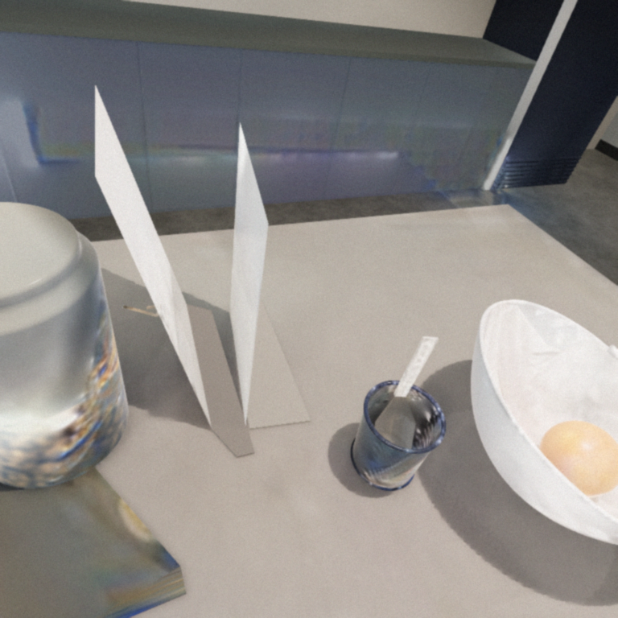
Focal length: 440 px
Of the two, the white bowl located at (500, 425) and the utensil located at (398, 426), the one nearest the camera is the white bowl.
Along the camera's viewing axis, point (547, 504) is 444 millimetres out.
Of point (526, 372) and point (545, 461), the one nearer the lens is point (545, 461).
Along the camera's viewing axis, the sign stand located at (216, 381) is 600 millimetres out.
Looking through the camera, point (245, 146) is about 473 millimetres away.
From where the picture was taken, point (530, 430) is about 591 millimetres away.
Point (479, 351) lies at roughly 488 millimetres from the camera.
Relative to the camera, point (154, 264) sits at a depth of 531 millimetres.
